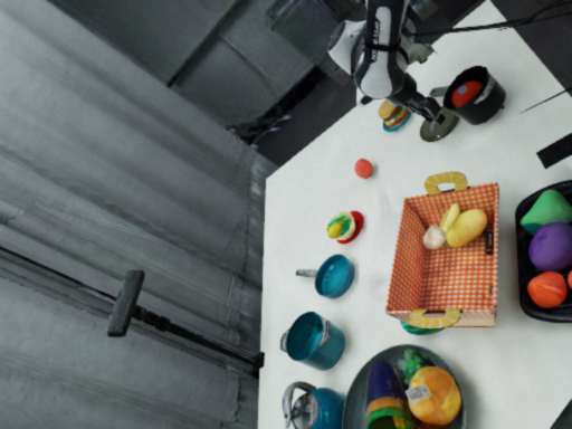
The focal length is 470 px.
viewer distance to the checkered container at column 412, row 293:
86.8 centimetres
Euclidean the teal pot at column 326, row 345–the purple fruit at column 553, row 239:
48.6 centimetres
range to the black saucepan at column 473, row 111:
102.9 centimetres
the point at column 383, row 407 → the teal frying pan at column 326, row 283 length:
42.9 centimetres
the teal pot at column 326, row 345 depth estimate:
99.3 centimetres
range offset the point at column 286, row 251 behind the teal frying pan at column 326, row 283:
21.5 centimetres
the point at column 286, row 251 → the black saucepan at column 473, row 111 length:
65.2 centimetres
